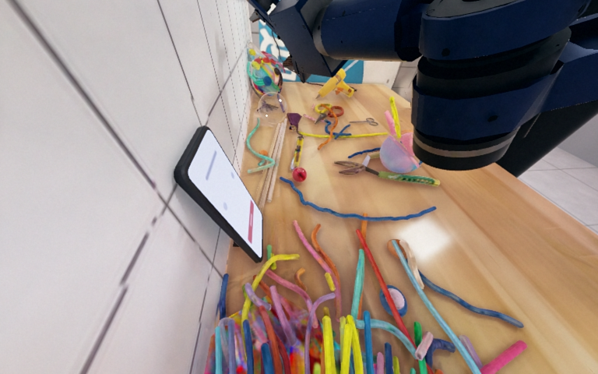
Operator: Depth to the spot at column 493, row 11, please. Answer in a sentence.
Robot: The distance between the lens and the spot at column 493, row 11 is 74 millimeters.
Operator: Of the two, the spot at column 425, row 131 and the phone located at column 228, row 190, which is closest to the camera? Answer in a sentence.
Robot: Measured from the camera, the closer of the spot at column 425, row 131 and the phone located at column 228, row 190 is the spot at column 425, row 131.
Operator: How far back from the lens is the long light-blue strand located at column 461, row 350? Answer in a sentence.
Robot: The long light-blue strand located at column 461, row 350 lies at roughly 166 millimeters from the camera.
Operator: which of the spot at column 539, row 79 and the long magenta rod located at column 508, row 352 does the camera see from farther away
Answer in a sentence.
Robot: Of the two, the spot at column 539, row 79 and the long magenta rod located at column 508, row 352, the farther is the long magenta rod located at column 508, row 352.
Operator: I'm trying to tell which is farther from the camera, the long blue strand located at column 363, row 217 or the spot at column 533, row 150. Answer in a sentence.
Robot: Of the pair the long blue strand located at column 363, row 217 and the spot at column 533, row 150, the one farther out is the spot at column 533, row 150.
